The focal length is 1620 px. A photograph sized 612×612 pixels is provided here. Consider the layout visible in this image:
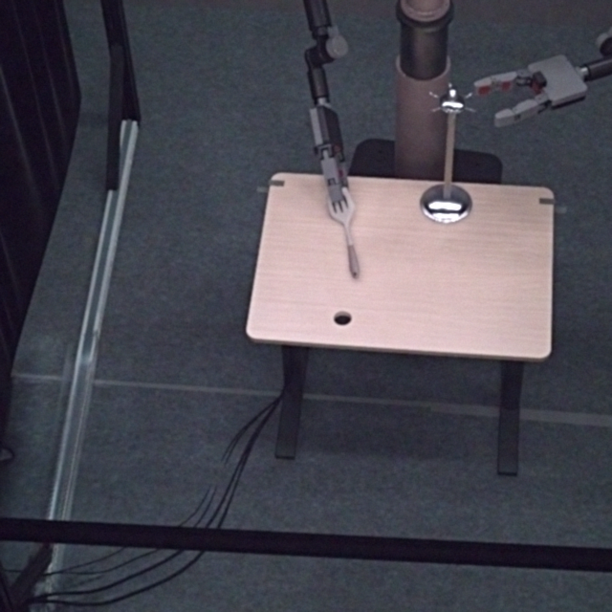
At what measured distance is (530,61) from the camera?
19.249ft

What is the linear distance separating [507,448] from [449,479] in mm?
194

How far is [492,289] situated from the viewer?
4355 millimetres

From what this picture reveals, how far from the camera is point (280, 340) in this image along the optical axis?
427.4cm

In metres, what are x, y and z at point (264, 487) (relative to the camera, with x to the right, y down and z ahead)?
(-0.123, 0.536, 4.783)

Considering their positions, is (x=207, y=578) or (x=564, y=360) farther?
(x=564, y=360)

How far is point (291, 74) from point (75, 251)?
109.1 centimetres

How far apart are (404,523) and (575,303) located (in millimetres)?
985

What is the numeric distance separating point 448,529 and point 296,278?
88.6 cm

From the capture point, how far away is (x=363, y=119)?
5.715 meters

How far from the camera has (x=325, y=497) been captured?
15.595 feet

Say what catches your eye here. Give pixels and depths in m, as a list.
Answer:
- utensil stand (439,196): 4.540 m
- slotted spatula (345,218): 4.506 m

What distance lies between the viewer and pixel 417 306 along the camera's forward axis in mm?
4327

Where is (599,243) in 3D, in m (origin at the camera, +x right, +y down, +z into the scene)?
(0.965, -0.206, 5.323)

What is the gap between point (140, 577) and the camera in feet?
15.127

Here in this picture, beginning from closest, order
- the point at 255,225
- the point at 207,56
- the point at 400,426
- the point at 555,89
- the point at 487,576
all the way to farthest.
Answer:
1. the point at 555,89
2. the point at 487,576
3. the point at 400,426
4. the point at 255,225
5. the point at 207,56

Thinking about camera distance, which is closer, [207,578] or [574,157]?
[207,578]

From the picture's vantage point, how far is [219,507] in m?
4.740
